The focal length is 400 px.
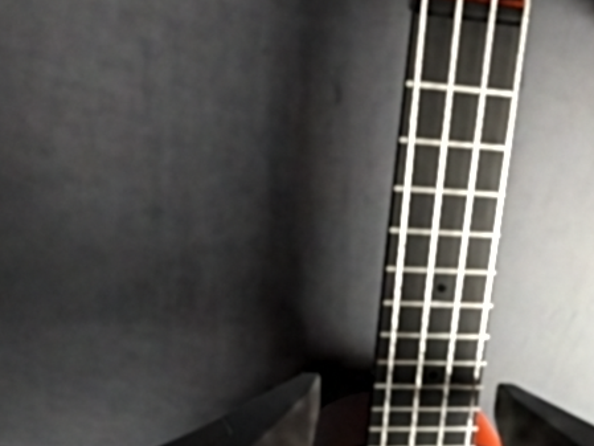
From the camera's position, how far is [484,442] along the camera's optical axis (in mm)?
104

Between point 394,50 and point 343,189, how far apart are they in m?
0.041

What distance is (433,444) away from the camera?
0.327 feet

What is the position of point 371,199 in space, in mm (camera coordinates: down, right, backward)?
(-5, 27, -126)

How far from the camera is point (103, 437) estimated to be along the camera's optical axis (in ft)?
0.485

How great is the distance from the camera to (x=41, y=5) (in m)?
0.131

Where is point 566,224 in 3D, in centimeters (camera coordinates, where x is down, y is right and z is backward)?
(0.1, 9.4, -11.9)

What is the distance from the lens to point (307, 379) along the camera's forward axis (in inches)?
3.78

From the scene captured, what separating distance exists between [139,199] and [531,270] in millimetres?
127

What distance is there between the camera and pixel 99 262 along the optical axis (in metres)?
0.139

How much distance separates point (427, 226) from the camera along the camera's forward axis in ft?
0.304

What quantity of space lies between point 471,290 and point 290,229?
60mm

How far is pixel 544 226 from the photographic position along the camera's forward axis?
0.394 feet

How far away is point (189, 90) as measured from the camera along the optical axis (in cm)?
12.9

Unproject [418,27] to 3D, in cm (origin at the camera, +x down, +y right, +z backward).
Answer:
(-3.9, 2.8, -8.8)

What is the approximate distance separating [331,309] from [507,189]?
7.0cm
